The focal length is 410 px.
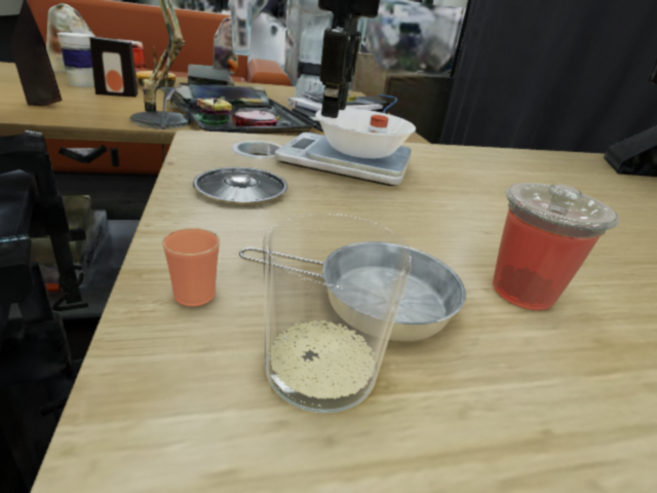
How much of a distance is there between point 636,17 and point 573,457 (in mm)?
1555

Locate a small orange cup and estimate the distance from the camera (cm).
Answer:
(182,249), 33.5 cm

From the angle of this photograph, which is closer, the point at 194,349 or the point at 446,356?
the point at 194,349

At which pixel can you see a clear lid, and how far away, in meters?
(545, 203), 0.378 meters

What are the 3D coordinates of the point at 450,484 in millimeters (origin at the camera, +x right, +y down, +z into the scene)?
(66, 130, 226)

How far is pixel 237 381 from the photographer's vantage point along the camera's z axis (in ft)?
0.89

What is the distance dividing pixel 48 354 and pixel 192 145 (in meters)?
0.42

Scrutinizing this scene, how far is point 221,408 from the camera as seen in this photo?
0.825 feet

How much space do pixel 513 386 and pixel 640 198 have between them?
0.59 m

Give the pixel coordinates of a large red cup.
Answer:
(523, 251)

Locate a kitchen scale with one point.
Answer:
[375, 169]

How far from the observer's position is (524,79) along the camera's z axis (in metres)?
1.78

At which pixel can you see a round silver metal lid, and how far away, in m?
(232,190), 0.513 m

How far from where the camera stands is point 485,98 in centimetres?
204.9

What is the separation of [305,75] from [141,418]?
134.2 cm

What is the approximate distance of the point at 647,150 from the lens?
0.80m

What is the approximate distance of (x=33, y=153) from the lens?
0.51 meters

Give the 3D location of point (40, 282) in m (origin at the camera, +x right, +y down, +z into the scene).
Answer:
(-0.225, 0.029, 0.324)

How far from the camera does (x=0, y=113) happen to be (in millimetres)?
983

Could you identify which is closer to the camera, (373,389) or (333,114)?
(373,389)

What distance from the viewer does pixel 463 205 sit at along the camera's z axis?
58.1 cm

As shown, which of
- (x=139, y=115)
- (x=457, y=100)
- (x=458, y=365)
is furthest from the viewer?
(x=457, y=100)

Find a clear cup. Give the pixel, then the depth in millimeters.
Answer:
(342, 346), 224 millimeters
